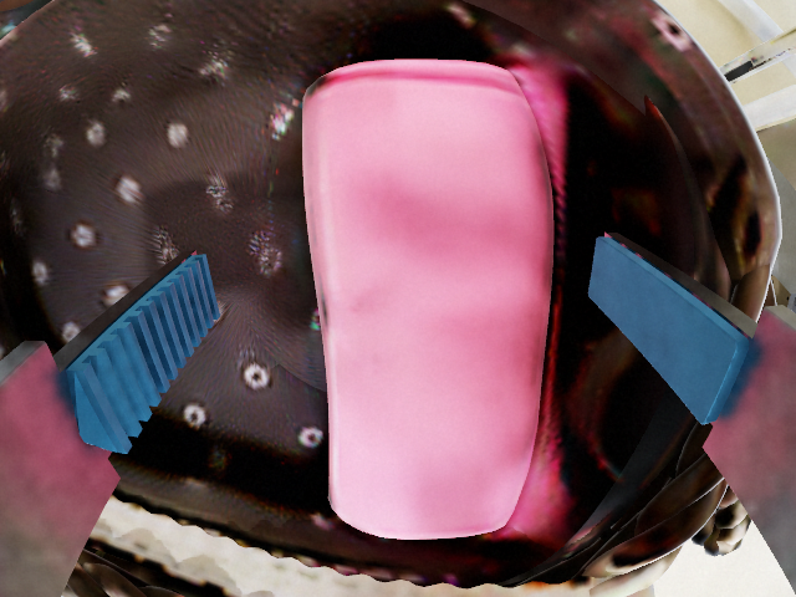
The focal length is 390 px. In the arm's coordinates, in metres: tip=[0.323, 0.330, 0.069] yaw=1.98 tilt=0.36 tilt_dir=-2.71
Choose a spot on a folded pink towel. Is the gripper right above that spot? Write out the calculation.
Folded pink towel: at (387, 253)
Where the gripper would land: (403, 271)
Error right in the picture ≈ -0.004 m
Error up in the picture ≈ 0.005 m
Picture right, in the arm's axes = (cos(yaw), sin(yaw)) = (cos(1.98), sin(1.98)) = (-0.398, 0.917)
Picture up, in the arm's axes = (-sin(yaw), cos(yaw)) = (-0.917, -0.398)
Move = error right * picture right + error up * picture up = -0.004 * (-0.398, 0.917) + 0.005 * (-0.917, -0.398) = (-0.003, -0.006) m
Goal = tip + move = (0.323, 0.330) + (-0.003, -0.006) = (0.320, 0.324) m
Distance to move = sqrt((-0.003)^2 + (-0.006)^2) = 0.007 m
Lined up (within 0.02 m)? 0.007 < 0.02, so yes
